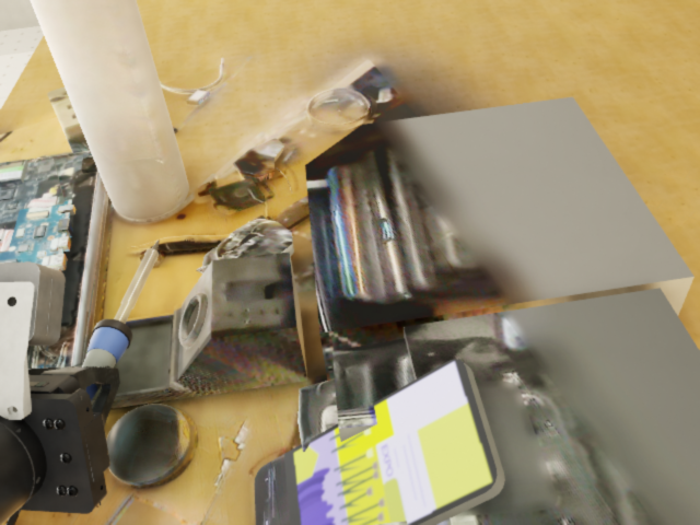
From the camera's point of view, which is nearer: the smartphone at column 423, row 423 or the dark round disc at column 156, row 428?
the smartphone
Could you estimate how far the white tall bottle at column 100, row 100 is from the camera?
54.1 cm
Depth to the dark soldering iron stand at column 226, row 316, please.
45.8 cm
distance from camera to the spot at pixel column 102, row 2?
49.5 cm
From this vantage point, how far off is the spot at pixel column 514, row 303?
45.0 cm
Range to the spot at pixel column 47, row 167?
67.8 cm
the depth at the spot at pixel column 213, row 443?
46.4 cm
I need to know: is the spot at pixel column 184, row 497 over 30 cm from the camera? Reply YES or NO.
YES
